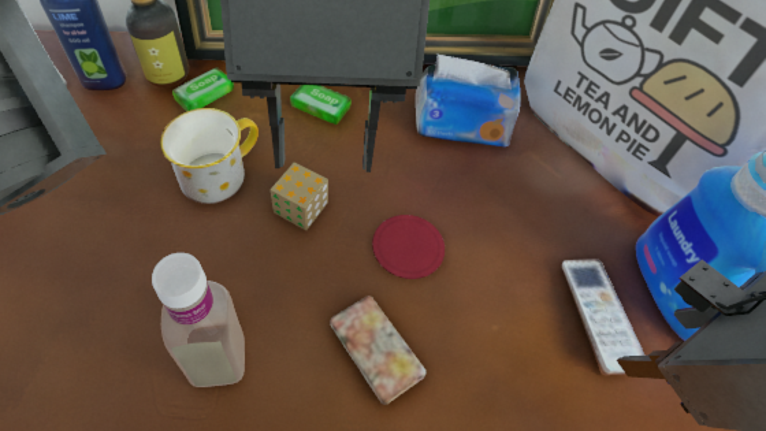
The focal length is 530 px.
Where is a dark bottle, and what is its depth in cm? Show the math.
Position in the image: (152, 38)
Edges: (134, 49), (181, 36)
Size in pixels = √((181 − 134)² + (49 − 36)²) = 49 px
Actual size ≈ 7.1 cm
Distance from the camera = focal length × actual size / size in pixels = 530 × 7.1 / 49 = 76.8 cm
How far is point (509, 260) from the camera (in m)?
0.66
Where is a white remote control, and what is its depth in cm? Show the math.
Position in the image: (602, 334)
Edges: (582, 323), (621, 305)
Size in pixels = √((621 − 582)² + (323 − 305)²) = 43 px
Actual size ≈ 5.1 cm
Distance from the camera = focal length × actual size / size in pixels = 530 × 5.1 / 43 = 62.9 cm
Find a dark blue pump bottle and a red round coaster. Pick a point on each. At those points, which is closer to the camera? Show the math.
Dark blue pump bottle: at (100, 73), depth ≈ 81.2 cm
Red round coaster: at (406, 257), depth ≈ 65.6 cm
Comparison: 65.6 < 81.2
Closer to the camera: red round coaster
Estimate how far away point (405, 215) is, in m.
0.69
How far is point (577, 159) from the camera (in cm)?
75.7
